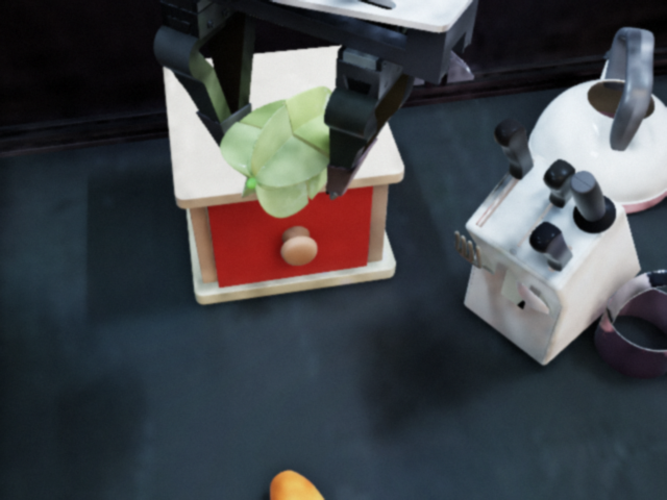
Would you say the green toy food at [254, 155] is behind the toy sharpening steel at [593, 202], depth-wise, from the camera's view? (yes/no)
no

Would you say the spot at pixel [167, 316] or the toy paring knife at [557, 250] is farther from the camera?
The spot at pixel [167, 316], it's more distant.

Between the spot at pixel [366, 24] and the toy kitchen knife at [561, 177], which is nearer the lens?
That would be the spot at pixel [366, 24].

